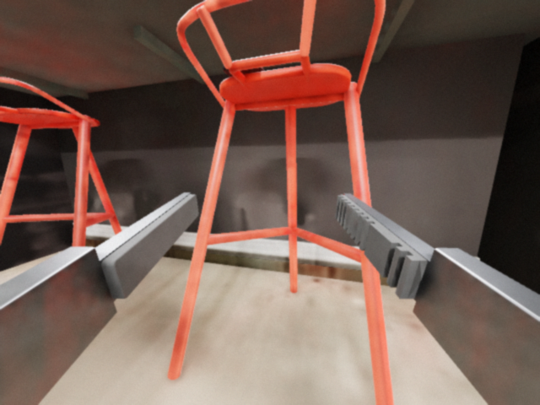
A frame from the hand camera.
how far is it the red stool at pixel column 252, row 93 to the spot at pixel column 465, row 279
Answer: roughly 53.2 cm
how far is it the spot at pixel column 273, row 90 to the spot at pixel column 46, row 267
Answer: roughly 51.3 cm
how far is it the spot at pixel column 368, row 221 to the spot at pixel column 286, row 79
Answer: roughly 42.9 cm
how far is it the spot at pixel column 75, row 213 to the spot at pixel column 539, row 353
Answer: roughly 98.9 cm
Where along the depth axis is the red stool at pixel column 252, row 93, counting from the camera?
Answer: The depth is 47.7 cm.
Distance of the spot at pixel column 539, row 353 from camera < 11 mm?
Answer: no
